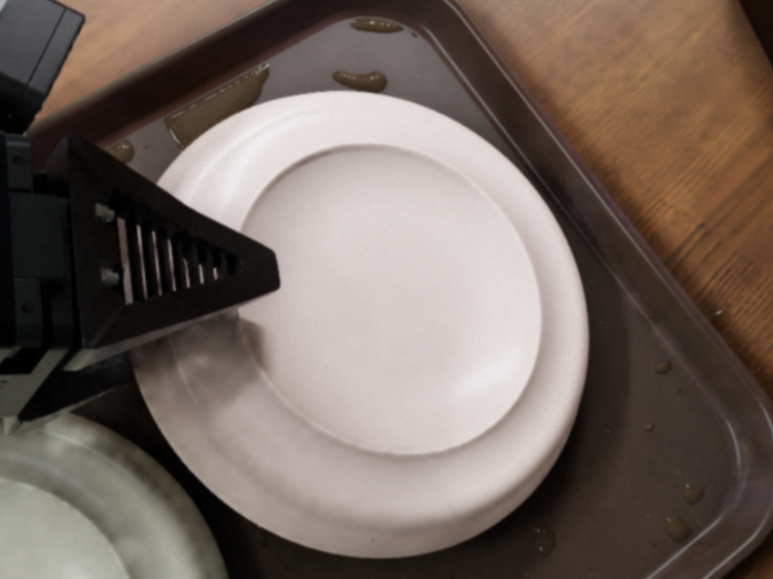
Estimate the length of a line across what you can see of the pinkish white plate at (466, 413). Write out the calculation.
Actual span ≈ 17.5 cm
Edges: (325, 552), (401, 99)
Span in pixels = √((401 − 325)² + (552 − 99)²) = 459 px
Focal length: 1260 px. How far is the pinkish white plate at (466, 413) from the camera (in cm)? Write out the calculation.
Depth = focal length × actual span / span in pixels = 1260 × 17.5 / 459 = 48.0 cm
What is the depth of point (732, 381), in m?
0.518
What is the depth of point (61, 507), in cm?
43.9
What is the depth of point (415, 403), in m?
0.451
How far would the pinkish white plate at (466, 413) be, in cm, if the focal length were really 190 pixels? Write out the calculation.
Depth = focal length × actual span / span in pixels = 190 × 17.5 / 459 = 7.2 cm
